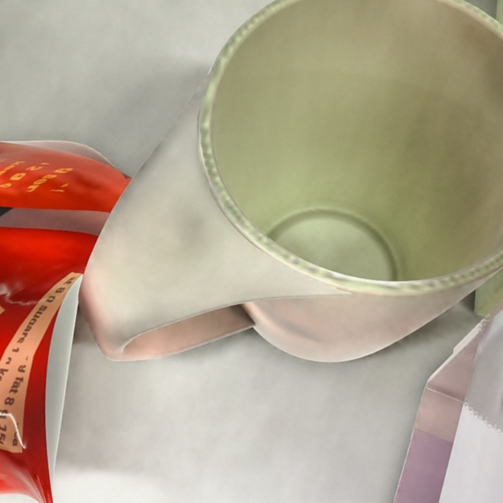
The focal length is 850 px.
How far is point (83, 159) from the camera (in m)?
0.258
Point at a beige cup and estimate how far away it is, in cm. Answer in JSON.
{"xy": [370, 85], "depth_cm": 24.0}
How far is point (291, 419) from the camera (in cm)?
26.3
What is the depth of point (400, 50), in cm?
22.6
